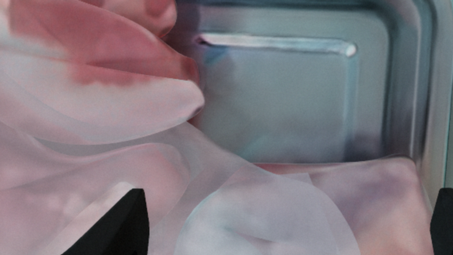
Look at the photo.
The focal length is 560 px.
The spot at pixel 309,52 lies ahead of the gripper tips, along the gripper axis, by 18.8 cm.
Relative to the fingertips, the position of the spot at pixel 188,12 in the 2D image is higher.
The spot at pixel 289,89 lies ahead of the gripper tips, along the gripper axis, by 17.8 cm.
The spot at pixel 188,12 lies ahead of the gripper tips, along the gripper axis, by 20.1 cm.
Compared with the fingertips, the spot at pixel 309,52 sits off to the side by 2.4 cm to the right.
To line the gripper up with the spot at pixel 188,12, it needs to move 4.5 cm to the left.
